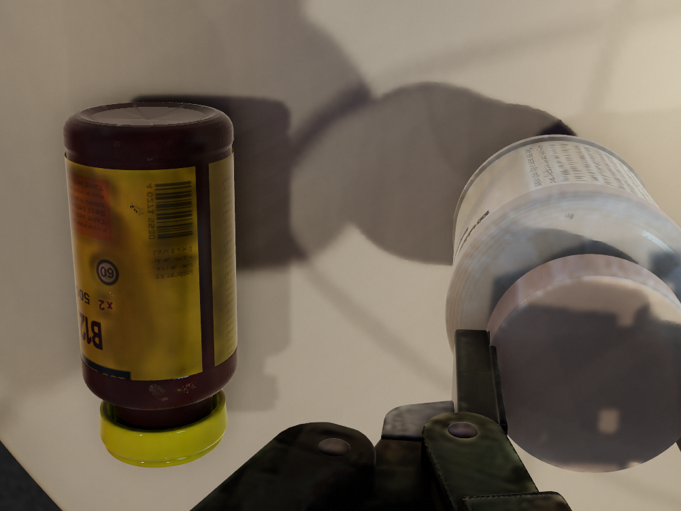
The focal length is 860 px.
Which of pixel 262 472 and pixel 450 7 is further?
pixel 450 7

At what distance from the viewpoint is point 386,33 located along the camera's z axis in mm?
261

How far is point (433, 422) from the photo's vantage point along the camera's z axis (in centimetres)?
12.3

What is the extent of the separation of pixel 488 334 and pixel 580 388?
19 mm

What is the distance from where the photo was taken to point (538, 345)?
153 millimetres

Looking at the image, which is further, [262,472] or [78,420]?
[78,420]

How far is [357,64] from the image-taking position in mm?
265

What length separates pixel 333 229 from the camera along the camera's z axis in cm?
28.3

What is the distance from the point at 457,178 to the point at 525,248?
105 millimetres

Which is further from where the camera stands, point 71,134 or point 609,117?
point 609,117

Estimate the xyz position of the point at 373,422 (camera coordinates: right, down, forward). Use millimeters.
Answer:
(12, 58, 304)

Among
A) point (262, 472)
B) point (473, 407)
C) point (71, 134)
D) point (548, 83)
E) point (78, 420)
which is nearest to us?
point (262, 472)

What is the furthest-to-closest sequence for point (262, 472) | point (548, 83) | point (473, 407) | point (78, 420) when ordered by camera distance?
point (78, 420) > point (548, 83) > point (473, 407) > point (262, 472)

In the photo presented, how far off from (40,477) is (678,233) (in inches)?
10.11

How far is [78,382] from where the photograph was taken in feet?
1.032

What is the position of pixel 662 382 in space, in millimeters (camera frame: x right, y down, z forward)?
(57, 22, 152)

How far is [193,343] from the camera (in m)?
0.255

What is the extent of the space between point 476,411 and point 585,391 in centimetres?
3.3

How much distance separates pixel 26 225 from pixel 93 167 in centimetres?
7.3

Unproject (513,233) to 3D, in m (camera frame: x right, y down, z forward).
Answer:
(0.034, -0.004, 0.171)

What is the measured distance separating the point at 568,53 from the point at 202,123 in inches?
4.34

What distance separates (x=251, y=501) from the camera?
104 millimetres

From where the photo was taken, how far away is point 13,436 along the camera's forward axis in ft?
1.068
